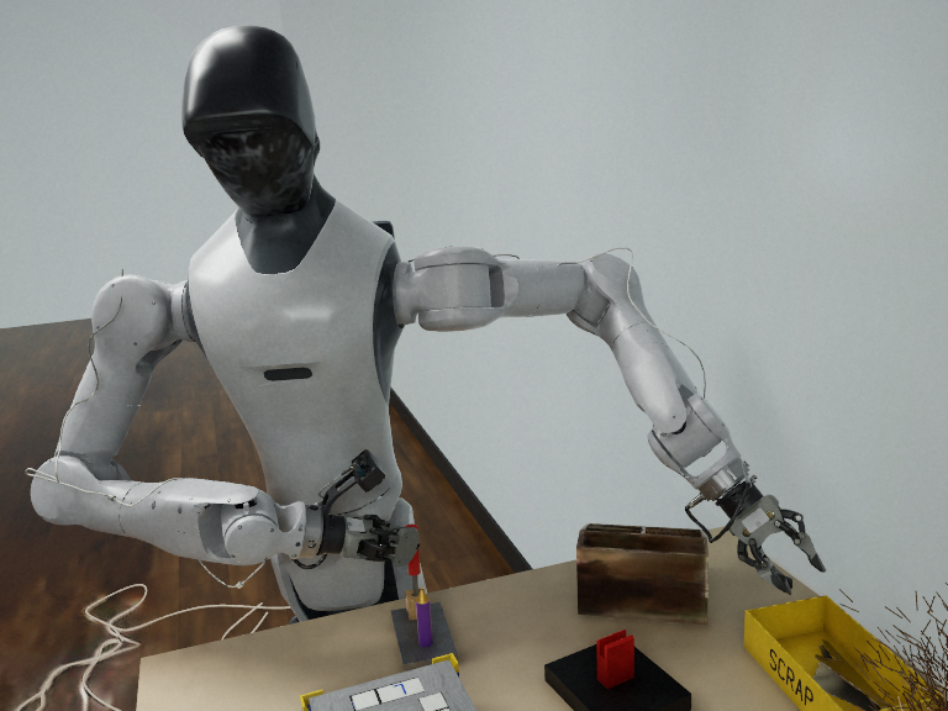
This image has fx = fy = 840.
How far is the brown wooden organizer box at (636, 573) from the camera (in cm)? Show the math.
Real size ≈ 19.5 cm
Opposite edges: (576, 570), (708, 577)
Apparent size = √((708 - 576)² + (577 - 570)²) = 132 px
Distance = focal length × real size / apparent size = 840 × 19.5 / 132 = 124.1 cm
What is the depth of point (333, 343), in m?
1.180
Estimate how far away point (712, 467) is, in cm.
116.9
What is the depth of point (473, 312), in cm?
123.0
